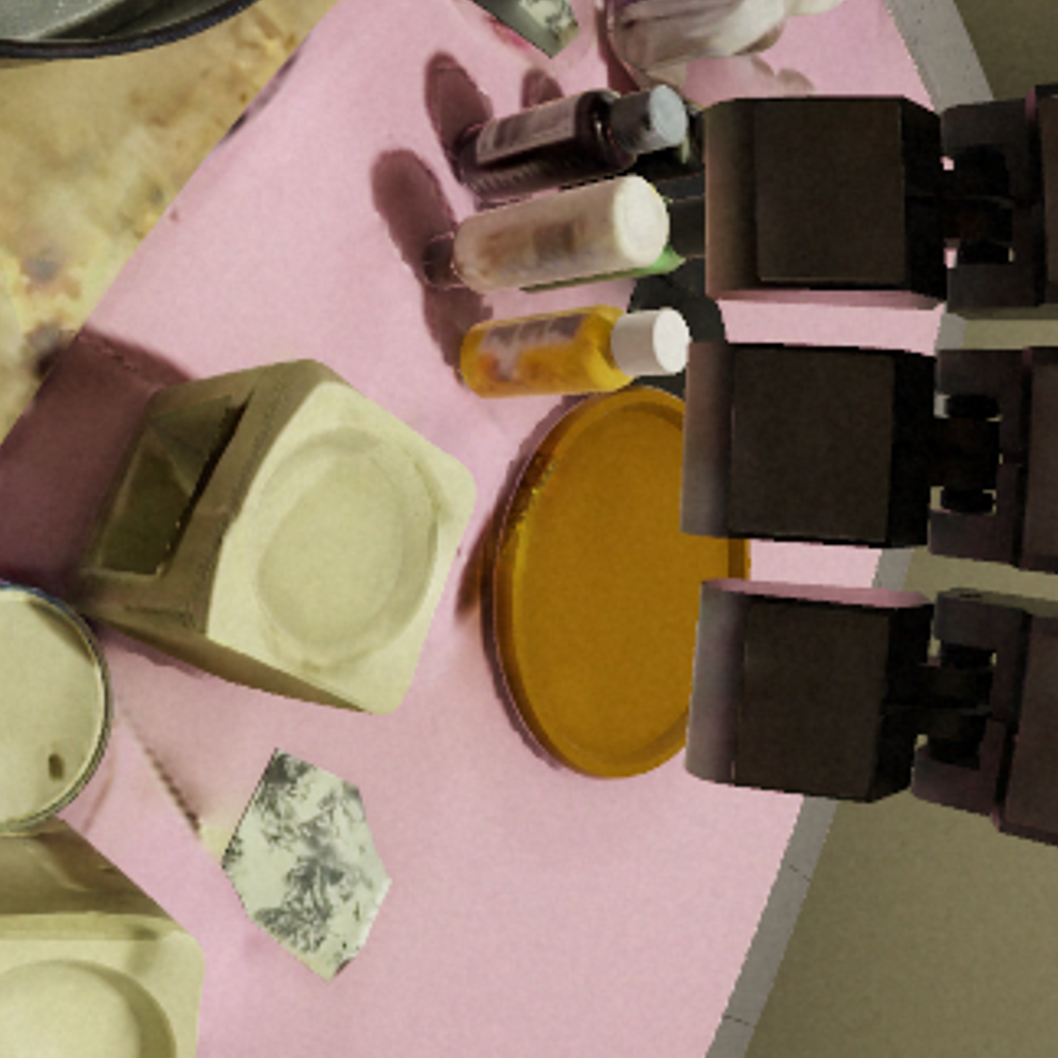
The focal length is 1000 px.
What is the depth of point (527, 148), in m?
0.38
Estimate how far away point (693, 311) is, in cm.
54.1
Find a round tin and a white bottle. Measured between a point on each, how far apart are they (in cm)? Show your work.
Round tin: at (4, 726), depth ≈ 26.0 cm
White bottle: at (635, 226), depth ≈ 33.3 cm
Difference across the image ≈ 24.9 cm
Depth difference = 33.3 − 26.0 = 7.3 cm
Total distance = √(difference across the image² + depth difference²) = √(24.9² + 7.3²) = 25.9 cm
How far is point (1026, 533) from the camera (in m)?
0.12
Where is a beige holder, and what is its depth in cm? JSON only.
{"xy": [191, 527], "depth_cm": 24.7}
